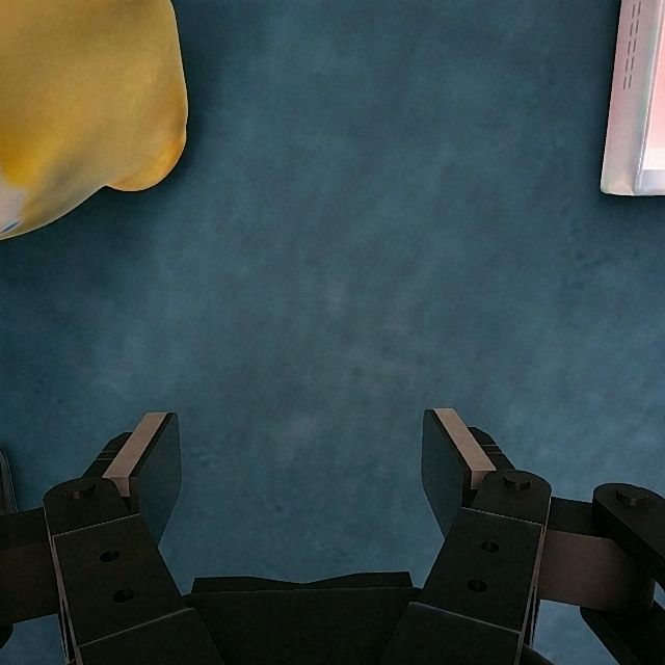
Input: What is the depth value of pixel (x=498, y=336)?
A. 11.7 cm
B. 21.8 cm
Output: B. 21.8 cm
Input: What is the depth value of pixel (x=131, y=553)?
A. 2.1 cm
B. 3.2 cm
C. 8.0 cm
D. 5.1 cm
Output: C. 8.0 cm
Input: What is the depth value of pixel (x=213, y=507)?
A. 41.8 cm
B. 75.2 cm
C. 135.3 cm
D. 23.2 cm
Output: D. 23.2 cm
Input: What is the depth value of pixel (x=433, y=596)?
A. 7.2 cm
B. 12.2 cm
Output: A. 7.2 cm
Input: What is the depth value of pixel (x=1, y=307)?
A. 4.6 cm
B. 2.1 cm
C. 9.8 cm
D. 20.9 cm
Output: D. 20.9 cm
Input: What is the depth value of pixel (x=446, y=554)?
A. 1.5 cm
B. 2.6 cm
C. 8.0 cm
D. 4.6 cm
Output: C. 8.0 cm
